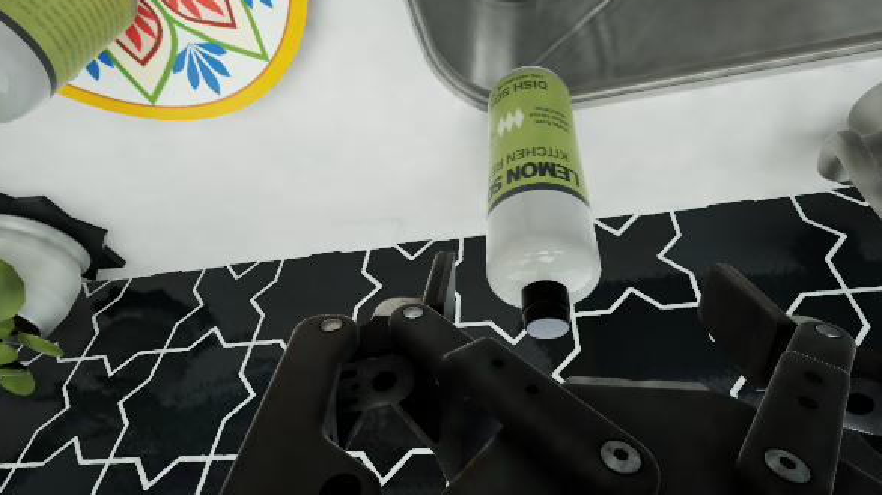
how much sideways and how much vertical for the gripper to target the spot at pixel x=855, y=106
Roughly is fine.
right: 10 in / up: 1 in

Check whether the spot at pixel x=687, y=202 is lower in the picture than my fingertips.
no

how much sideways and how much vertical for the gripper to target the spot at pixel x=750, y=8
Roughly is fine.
right: 8 in / up: 4 in

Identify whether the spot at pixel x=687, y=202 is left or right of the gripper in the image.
right

